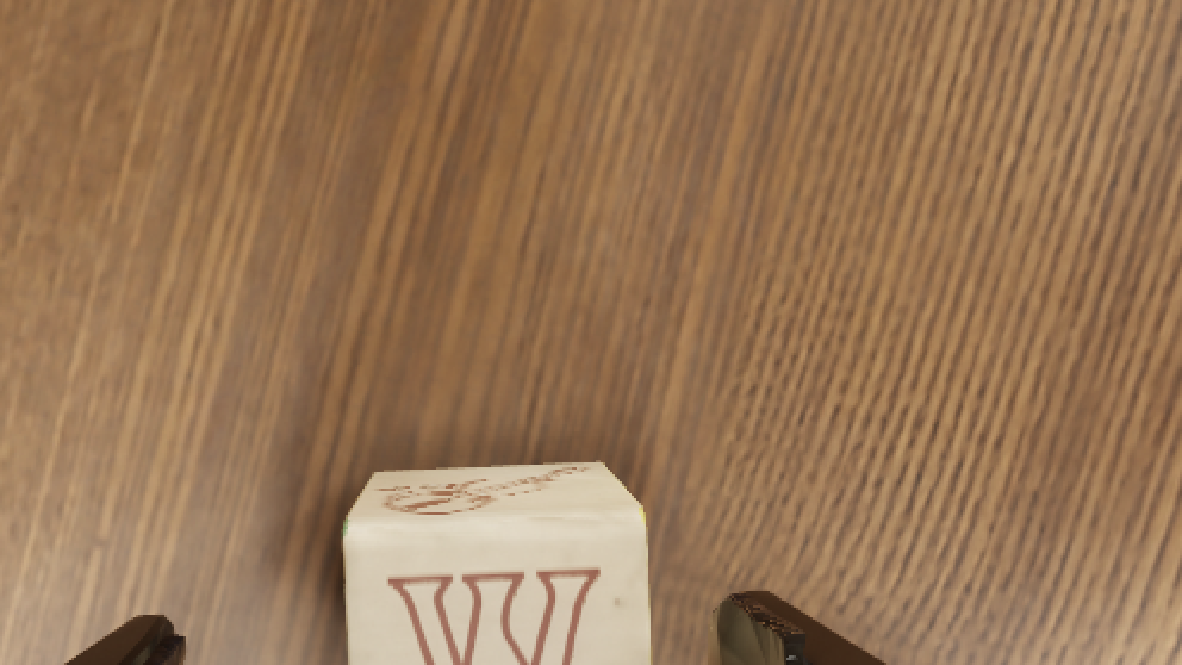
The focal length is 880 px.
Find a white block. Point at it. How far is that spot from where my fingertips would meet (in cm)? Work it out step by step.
Where the fingertips would meet: at (454, 645), depth ≈ 9.6 cm
White block: at (525, 635), depth ≈ 8.6 cm
Forward = object depth − fingertip depth = 8.6 − 9.6 = -1.0 cm
Right of the fingertips ≈ 0.7 cm
Down from the fingertips ≈ -0.4 cm
Distance = √(forward² + right² + down²) = √((-1.0)² + 0.7² + (-0.4)²) = 1.3 cm
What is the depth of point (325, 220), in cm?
11.5
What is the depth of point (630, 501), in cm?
8.9
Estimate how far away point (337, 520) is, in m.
0.116
